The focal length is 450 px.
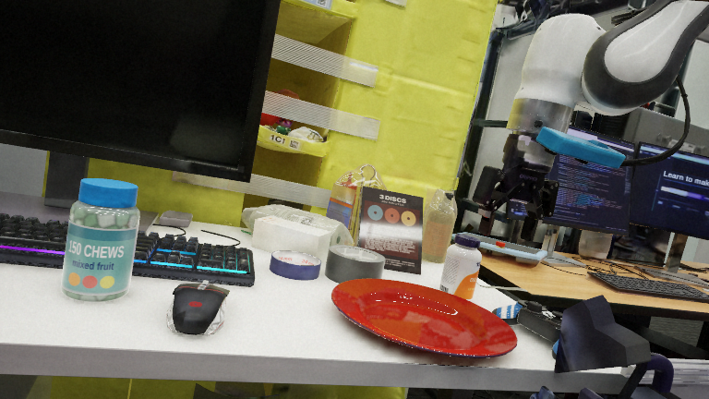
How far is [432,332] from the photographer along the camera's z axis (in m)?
0.609

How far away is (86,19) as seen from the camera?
732 millimetres

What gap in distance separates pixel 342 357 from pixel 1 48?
70.8 centimetres

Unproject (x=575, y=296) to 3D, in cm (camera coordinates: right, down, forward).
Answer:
(57.8, 25.4, 116.6)

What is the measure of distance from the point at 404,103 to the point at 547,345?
26.00 inches

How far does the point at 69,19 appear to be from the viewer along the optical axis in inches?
28.52

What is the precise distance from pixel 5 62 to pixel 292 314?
60.5cm

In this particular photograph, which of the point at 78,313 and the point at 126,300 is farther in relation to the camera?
the point at 126,300

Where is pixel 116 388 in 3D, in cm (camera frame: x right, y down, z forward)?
(-54.4, 43.2, 102.1)

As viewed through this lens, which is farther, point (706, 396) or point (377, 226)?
point (377, 226)

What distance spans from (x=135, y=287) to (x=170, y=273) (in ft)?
0.175

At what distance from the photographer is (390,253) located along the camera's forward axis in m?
0.914

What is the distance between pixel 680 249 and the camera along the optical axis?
186.2 centimetres

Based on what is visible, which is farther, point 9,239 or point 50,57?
point 50,57

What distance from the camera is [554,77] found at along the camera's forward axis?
2.094ft

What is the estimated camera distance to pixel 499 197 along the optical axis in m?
0.677

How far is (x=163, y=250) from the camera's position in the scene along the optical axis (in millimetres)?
672

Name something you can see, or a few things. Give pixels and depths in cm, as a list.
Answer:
- bottle (97, 239): 49.5 cm
- red plate (436, 322): 65.1 cm
- dvd case (389, 221): 93.9 cm
- black lit keyboard (175, 262): 62.9 cm
